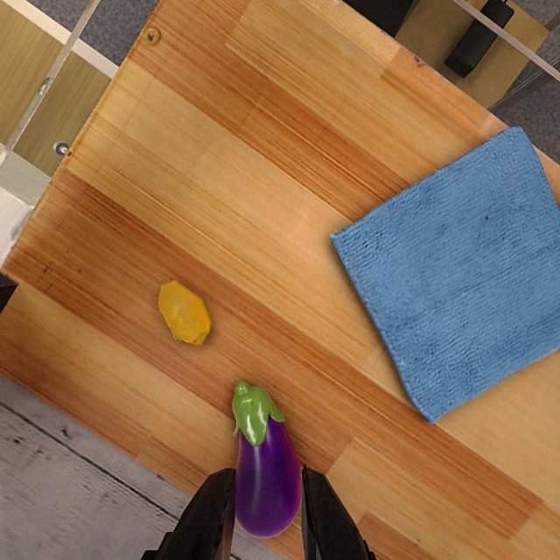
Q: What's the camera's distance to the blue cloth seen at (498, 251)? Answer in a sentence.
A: From the lens, the blue cloth seen at (498, 251) is about 12.9 centimetres away.
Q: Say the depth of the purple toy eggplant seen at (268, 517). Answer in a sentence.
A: The purple toy eggplant seen at (268, 517) lies at roughly 13.0 centimetres from the camera.
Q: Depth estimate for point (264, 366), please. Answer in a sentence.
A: The distance between the lens and point (264, 366) is 14.2 centimetres.
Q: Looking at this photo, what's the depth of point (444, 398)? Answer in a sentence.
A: In this image, the depth of point (444, 398) is roughly 13.6 centimetres.
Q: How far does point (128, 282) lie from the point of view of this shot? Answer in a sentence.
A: From the viewpoint of this photo, point (128, 282) is 13.9 centimetres away.
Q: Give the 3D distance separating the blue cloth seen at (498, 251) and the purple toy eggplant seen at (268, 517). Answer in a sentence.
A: Between the blue cloth seen at (498, 251) and the purple toy eggplant seen at (268, 517), the distance is 16.9 centimetres.
